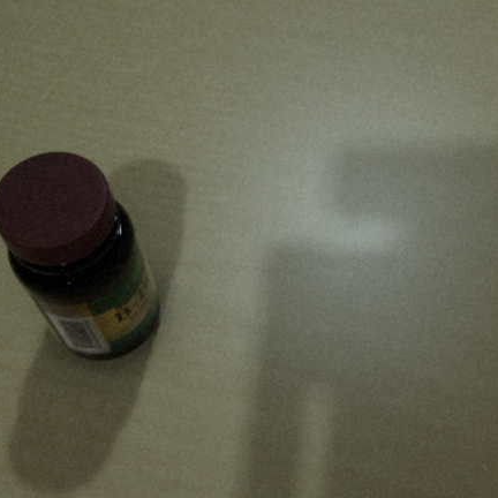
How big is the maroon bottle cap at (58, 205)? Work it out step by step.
Physical span ~ 3.9 cm
Endpoints: (0, 235), (106, 182)
Span in the image = sqrt((106 - 0)**2 + (235 - 182)**2) = 119 px
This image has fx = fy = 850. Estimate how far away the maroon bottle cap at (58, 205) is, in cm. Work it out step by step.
Depth = focal length * physical span / span in the image = 850 * 3.9 / 119 = 27.9 cm
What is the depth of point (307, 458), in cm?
34.4
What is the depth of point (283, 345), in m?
0.37
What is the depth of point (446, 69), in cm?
44.4
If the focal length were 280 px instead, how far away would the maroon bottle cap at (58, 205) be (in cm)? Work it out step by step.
Depth = focal length * physical span / span in the image = 280 * 3.9 / 119 = 9.2 cm
